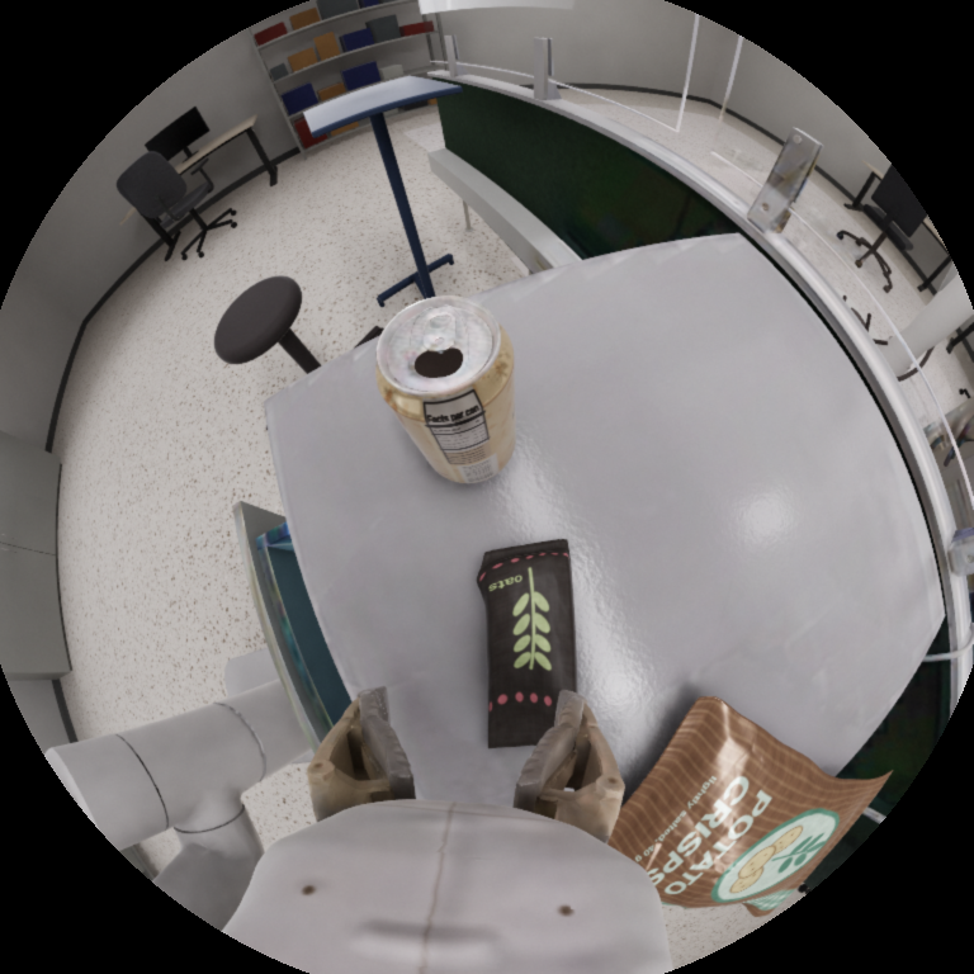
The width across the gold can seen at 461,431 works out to 0.062 m.
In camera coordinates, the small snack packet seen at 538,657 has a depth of 0.202 m.
